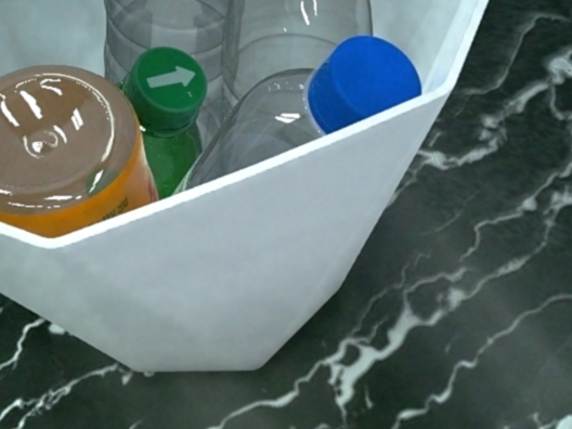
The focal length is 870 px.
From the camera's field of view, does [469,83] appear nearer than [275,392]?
No

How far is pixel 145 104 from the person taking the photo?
0.325 metres

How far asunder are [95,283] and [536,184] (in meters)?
0.341

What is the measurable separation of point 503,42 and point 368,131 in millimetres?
372

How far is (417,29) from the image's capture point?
0.322 meters

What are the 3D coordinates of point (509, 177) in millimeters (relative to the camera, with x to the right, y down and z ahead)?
(125, -21, 490)

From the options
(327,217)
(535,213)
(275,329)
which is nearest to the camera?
(327,217)

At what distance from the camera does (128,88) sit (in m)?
0.331

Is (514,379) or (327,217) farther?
(514,379)

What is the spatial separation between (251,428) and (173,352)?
0.100m

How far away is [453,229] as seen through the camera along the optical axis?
1.571 feet

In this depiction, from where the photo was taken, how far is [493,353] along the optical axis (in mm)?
453

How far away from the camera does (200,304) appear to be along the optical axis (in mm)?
261

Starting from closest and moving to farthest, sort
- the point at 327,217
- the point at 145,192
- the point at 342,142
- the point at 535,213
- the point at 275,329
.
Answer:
the point at 342,142 → the point at 327,217 → the point at 145,192 → the point at 275,329 → the point at 535,213

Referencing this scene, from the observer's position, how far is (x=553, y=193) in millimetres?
487

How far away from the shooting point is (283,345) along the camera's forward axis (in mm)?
454

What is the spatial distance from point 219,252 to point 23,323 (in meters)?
0.276

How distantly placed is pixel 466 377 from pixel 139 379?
16.9cm

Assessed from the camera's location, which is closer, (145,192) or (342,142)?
(342,142)

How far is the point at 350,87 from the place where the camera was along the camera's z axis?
249 millimetres

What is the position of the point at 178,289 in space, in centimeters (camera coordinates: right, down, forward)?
(-2.9, 2.0, 23.3)

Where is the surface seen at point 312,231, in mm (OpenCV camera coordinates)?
(7, 5, 235)

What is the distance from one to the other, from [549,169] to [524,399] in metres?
0.131
